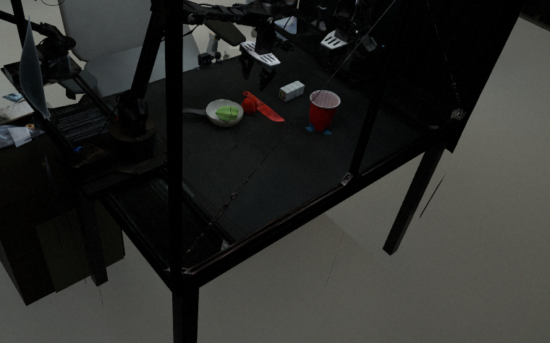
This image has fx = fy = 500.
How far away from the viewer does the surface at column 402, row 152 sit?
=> 1.61 metres
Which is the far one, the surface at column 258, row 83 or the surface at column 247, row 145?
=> the surface at column 258, row 83
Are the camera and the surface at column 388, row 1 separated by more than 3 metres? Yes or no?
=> no
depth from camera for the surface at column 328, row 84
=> 1.88 metres
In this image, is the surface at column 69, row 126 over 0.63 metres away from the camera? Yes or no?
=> yes
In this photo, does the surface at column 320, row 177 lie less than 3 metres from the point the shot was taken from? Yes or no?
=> yes
